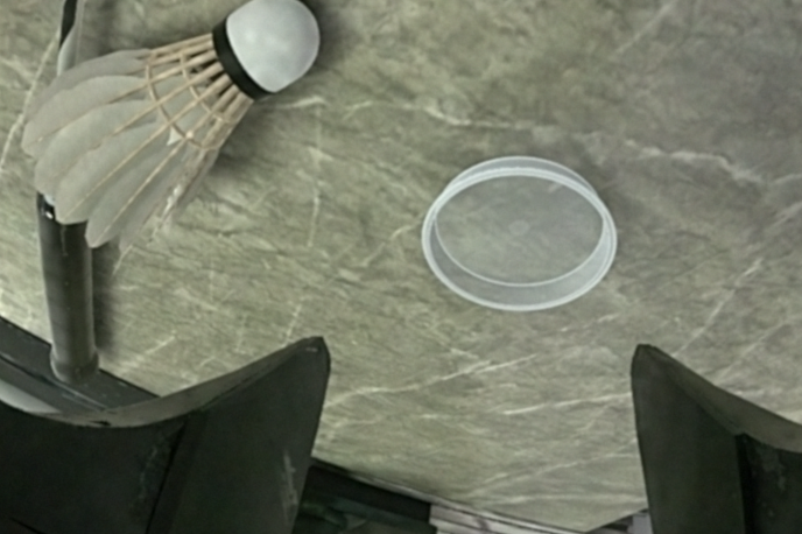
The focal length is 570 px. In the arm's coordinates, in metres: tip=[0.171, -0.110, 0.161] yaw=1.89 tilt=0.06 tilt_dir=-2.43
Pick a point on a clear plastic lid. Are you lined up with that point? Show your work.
Clear plastic lid: at (511, 205)
Spot straight below the gripper: (489, 178)
Gap right in the image ≈ 0.008 m
Gap up in the image ≈ -0.012 m
Image right, in the arm's axes = (cos(yaw), sin(yaw)) = (cos(1.89), sin(1.89)) = (-0.314, 0.949)
Image up, in the arm's axes = (-sin(yaw), cos(yaw)) = (-0.949, -0.314)
Move = gap right * image right + gap up * image up = 0.008 * (-0.314, 0.949) + (-0.012) * (-0.949, -0.314) = (0.009, 0.011) m
New position = tip + move = (0.171, -0.110) + (0.009, 0.011) = (0.180, -0.099) m
Length of the move = sqrt(0.009^2 + 0.011^2) = 0.014 m
Lined up (within 0.02 m)? 0.014 < 0.02, so yes
